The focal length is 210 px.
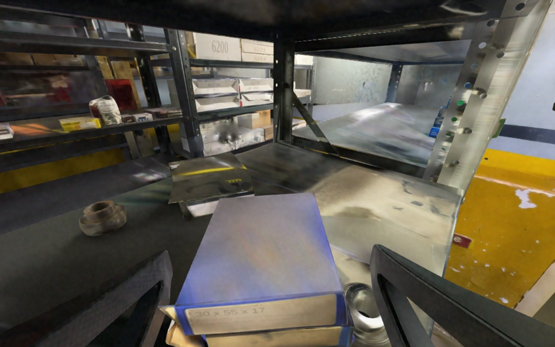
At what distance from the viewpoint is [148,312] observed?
0.259 feet

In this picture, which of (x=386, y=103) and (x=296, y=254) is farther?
(x=386, y=103)

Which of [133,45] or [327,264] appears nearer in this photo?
[327,264]

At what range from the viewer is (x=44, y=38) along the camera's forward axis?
570 millimetres

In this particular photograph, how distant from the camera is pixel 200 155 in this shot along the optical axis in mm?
1004

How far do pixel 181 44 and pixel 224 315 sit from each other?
97.7 centimetres

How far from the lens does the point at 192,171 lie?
289mm

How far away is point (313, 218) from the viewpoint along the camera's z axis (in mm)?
118

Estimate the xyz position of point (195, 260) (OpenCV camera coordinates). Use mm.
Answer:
(-38, 40, 95)

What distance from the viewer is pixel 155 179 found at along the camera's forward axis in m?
0.943

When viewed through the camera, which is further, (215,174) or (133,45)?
(133,45)

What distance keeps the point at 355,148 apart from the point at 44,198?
3.776ft

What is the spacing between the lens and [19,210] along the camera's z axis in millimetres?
740

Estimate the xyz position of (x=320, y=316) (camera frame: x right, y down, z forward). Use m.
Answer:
(0.017, 0.058, 0.084)

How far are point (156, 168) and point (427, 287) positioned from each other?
1195mm

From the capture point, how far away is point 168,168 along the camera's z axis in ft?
3.457

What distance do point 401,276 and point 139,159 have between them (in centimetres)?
136.5
